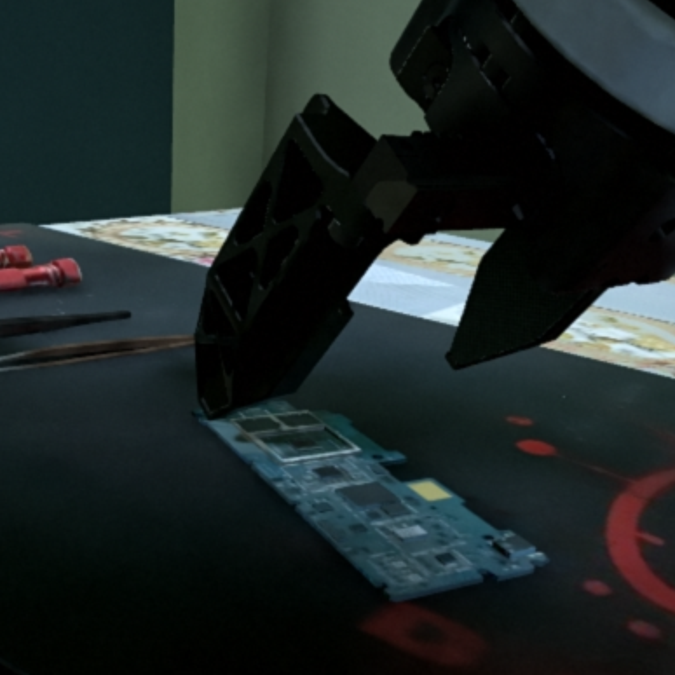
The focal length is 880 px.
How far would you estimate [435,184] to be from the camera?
129 millimetres

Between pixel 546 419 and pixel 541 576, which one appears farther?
pixel 546 419

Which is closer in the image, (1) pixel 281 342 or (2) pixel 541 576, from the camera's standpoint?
(1) pixel 281 342

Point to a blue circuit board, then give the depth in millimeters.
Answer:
(327, 470), 247 millimeters

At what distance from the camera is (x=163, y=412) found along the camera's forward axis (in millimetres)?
288

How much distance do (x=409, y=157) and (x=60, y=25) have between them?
1.622 m

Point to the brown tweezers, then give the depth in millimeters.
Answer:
[89, 347], 336 millimeters

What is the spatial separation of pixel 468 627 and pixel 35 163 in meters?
1.567

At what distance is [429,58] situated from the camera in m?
0.158

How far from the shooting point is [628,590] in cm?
20.1

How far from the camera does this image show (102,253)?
527mm

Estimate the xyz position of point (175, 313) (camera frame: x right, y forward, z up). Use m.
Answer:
(-0.074, 0.411, 0.011)

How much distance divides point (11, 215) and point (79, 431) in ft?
4.660

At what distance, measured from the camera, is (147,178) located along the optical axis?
1.828m

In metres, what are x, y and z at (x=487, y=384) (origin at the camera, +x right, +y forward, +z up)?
(0.059, 0.345, -0.019)

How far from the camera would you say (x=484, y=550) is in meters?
0.210

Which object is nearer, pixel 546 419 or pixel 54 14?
pixel 546 419

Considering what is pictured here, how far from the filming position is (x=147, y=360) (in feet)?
1.114

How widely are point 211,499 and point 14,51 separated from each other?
148.0 cm
